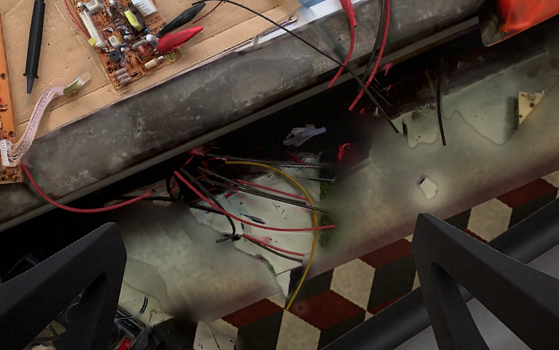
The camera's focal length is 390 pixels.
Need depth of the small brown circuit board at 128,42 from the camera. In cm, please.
40.7 centimetres

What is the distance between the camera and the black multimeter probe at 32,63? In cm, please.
39.9 centimetres

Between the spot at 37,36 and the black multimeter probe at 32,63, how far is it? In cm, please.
2.8 centimetres

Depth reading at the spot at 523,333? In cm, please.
7.2 centimetres

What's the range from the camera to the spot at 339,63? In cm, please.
41.3 centimetres

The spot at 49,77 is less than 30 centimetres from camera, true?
no

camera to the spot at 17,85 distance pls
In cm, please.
41.0 centimetres

